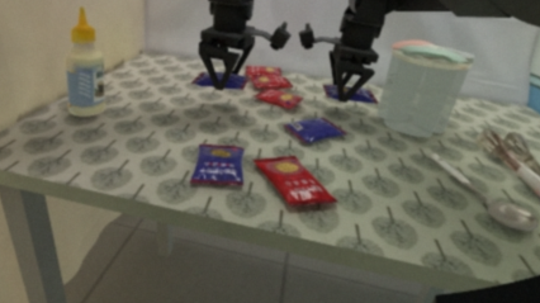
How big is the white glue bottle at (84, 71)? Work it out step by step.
Real size ≈ 12.3 cm
Edge pixels: (83, 44), (86, 116)
Size in pixels = √((86 - 83)² + (116 - 44)²) = 72 px
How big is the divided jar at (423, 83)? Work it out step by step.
Real size ≈ 16.6 cm
Edge pixels: (409, 135), (434, 45)
Size in pixels = √((434 - 409)² + (135 - 45)²) = 93 px
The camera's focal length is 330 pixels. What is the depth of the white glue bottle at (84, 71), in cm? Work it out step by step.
Depth = focal length · real size / size in pixels = 330 · 12.3 / 72 = 56.4 cm
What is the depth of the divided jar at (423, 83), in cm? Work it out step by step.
Depth = focal length · real size / size in pixels = 330 · 16.6 / 93 = 58.9 cm
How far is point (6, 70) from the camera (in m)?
0.516
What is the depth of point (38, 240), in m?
0.544
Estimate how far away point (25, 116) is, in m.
0.567
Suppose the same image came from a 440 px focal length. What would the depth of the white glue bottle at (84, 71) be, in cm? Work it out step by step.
Depth = focal length · real size / size in pixels = 440 · 12.3 / 72 = 75.2 cm
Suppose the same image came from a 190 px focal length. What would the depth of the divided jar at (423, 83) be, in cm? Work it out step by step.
Depth = focal length · real size / size in pixels = 190 · 16.6 / 93 = 33.9 cm
